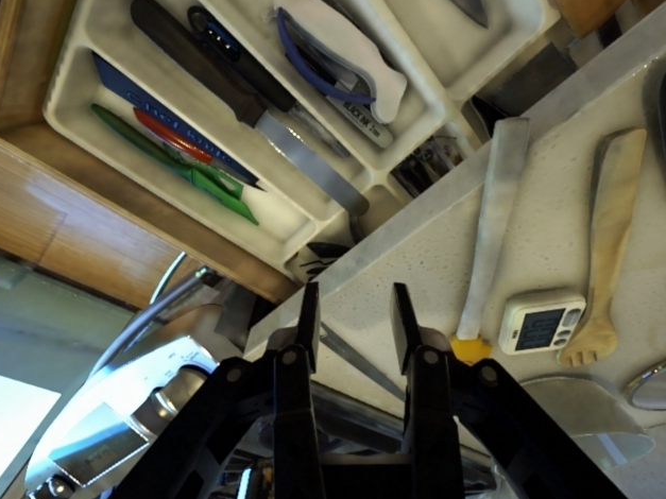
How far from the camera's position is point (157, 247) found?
4.537 feet

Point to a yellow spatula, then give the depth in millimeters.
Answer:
[471, 349], 280 millimeters

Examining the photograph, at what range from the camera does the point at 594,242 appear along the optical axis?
0.646 ft

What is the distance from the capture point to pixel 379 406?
1.296 feet

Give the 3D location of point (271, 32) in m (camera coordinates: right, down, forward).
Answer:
(-0.057, -0.208, 0.246)

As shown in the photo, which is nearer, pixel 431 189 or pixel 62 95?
pixel 431 189

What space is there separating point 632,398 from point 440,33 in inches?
20.54

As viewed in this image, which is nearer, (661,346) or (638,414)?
(661,346)

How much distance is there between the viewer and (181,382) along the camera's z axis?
299 mm

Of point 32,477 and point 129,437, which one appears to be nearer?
point 129,437

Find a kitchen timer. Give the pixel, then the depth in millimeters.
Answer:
(534,329), 252 millimeters

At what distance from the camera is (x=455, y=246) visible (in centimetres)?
21.1

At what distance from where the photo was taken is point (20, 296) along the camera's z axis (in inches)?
53.48

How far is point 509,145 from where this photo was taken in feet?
0.51

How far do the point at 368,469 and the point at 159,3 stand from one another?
35.4 cm

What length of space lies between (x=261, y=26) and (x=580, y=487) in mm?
346

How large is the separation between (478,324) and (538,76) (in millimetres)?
261

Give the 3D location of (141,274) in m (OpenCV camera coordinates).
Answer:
(-1.011, 0.124, 1.497)

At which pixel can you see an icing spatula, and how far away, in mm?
[151,26], 230 mm

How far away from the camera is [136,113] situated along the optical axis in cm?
28.8
